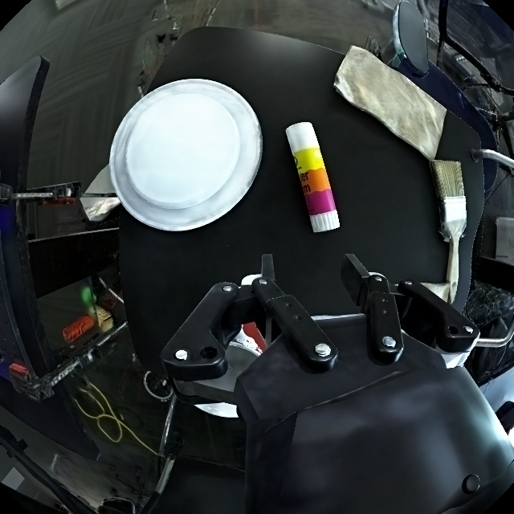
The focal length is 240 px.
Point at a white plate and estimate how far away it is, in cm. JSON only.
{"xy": [217, 150], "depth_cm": 23.4}
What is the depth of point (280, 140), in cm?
24.4
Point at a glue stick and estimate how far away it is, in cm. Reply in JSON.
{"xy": [323, 222], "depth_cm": 23.2}
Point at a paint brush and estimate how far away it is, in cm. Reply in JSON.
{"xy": [450, 200], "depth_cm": 23.5}
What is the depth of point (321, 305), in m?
0.28
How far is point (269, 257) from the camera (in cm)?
15.8
